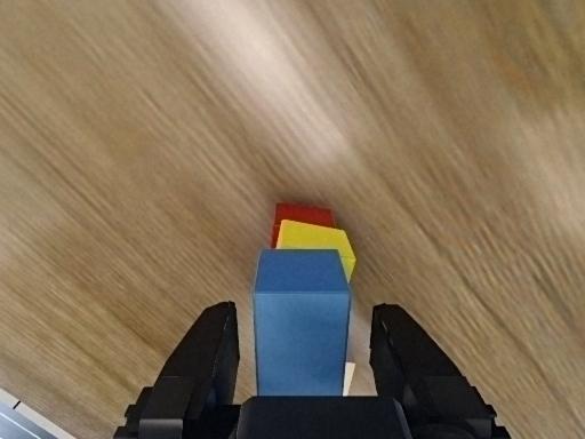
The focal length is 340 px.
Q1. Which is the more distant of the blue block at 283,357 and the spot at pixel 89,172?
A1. The spot at pixel 89,172.

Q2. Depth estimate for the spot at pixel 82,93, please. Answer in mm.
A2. Close to 165 mm.

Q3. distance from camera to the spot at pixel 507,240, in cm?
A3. I'd estimate 20 cm.

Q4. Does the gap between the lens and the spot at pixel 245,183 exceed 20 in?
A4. no

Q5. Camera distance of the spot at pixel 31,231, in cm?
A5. It's 19 cm away.

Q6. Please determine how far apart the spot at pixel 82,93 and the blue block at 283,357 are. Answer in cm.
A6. That's roughly 15 cm.

